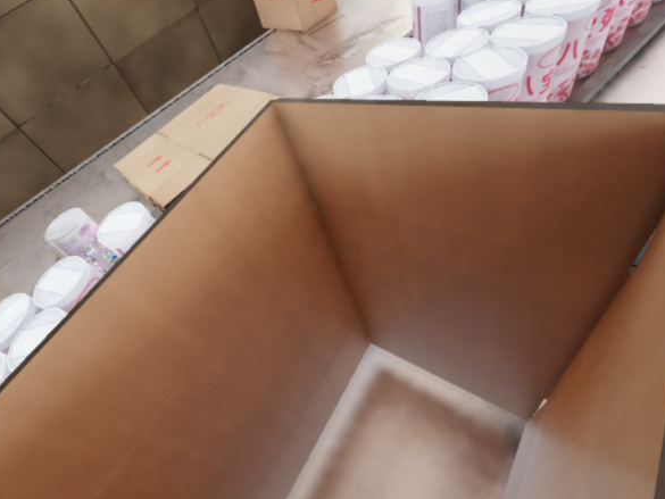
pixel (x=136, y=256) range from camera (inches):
4.2
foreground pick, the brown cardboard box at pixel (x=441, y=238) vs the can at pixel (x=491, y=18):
brown cardboard box
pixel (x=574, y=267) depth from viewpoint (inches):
5.7
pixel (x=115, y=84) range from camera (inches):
59.1
